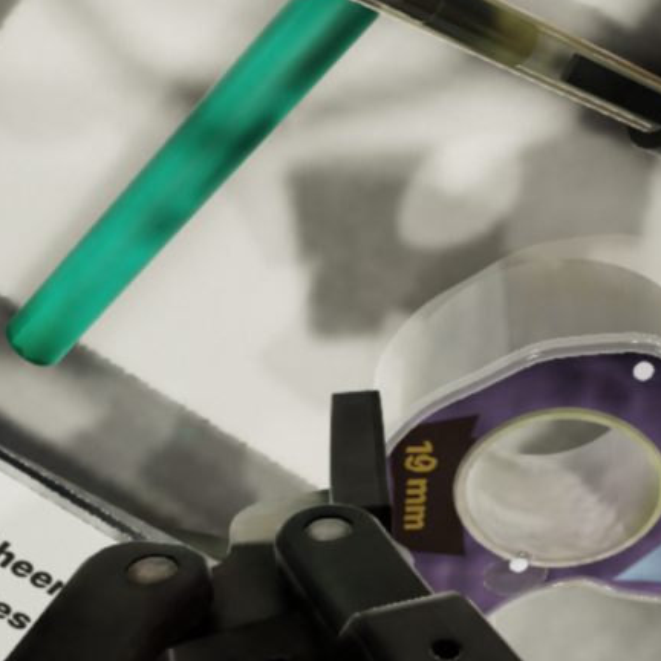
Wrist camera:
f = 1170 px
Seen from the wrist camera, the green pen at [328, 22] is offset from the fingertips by 0.032 m left.
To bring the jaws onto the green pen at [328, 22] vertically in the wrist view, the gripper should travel 0.057 m up.
